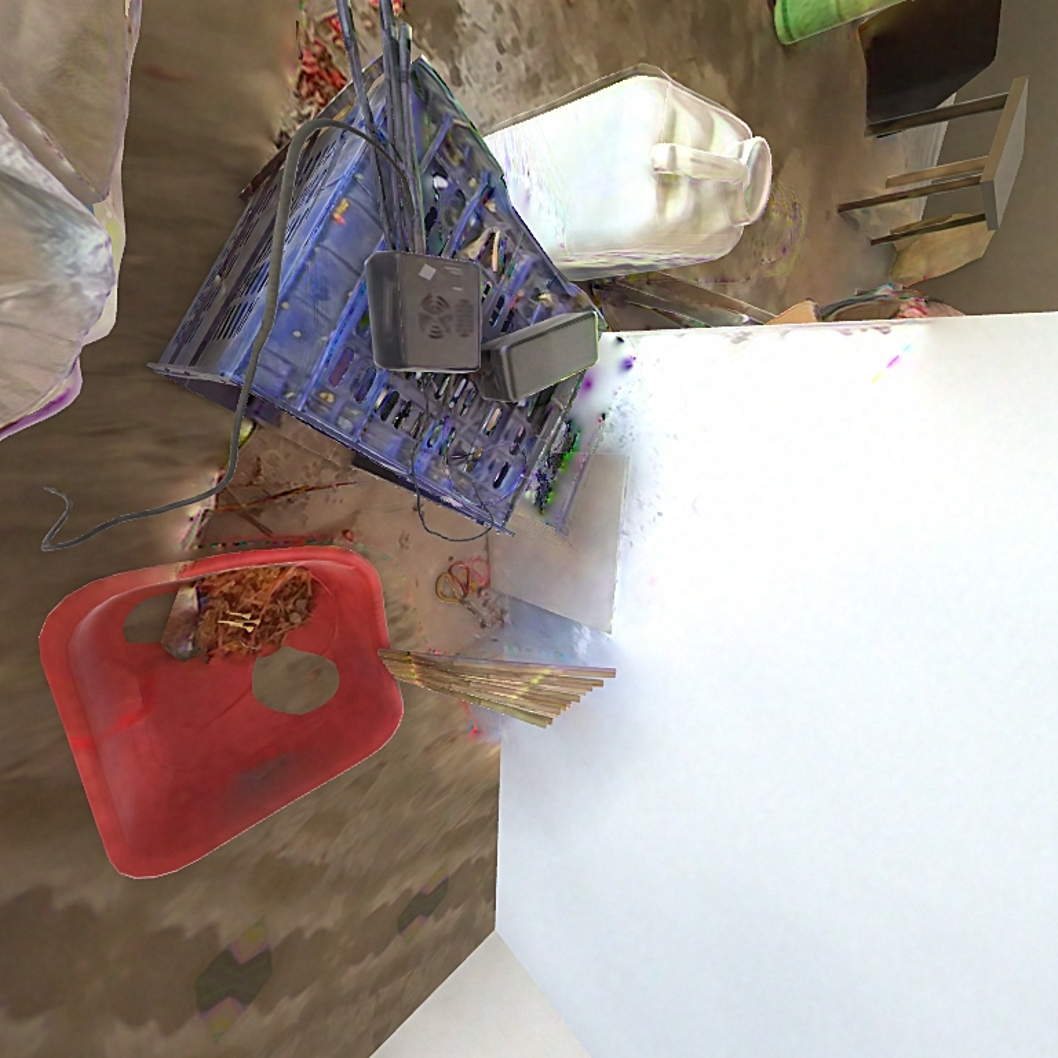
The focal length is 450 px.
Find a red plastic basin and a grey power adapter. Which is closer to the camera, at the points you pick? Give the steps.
Red plastic basin: pixel (166, 737), depth ≈ 72.1 cm
Grey power adapter: pixel (422, 334), depth ≈ 32.8 cm
Comparison: 32.8 < 72.1
Closer to the camera: grey power adapter
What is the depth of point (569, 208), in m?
0.673
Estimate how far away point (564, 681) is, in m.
0.744
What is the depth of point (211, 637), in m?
0.727
